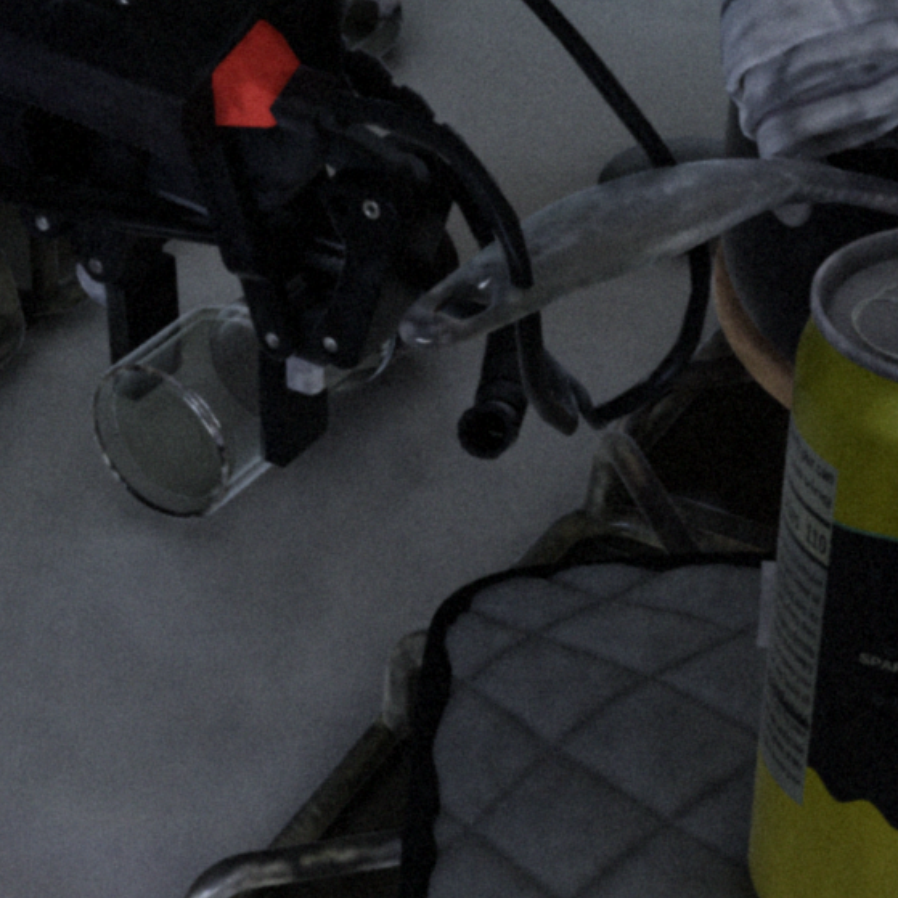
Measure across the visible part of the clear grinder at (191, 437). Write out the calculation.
Physical span ≈ 4.9 cm
Edge pixels: (159, 332), (214, 510)
Apparent span = √((214 - 159)² + (510 - 332)²) = 186 px
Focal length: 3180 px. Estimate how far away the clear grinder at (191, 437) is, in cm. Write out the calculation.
Distance from the camera = focal length · physical span / apparent span = 3180 · 4.9 / 186 = 83.8 cm
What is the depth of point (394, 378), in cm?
90.4
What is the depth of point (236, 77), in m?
0.66
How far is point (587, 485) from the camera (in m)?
0.83
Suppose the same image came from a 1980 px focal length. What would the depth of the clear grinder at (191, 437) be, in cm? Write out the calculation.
Distance from the camera = focal length · physical span / apparent span = 1980 · 4.9 / 186 = 52.2 cm
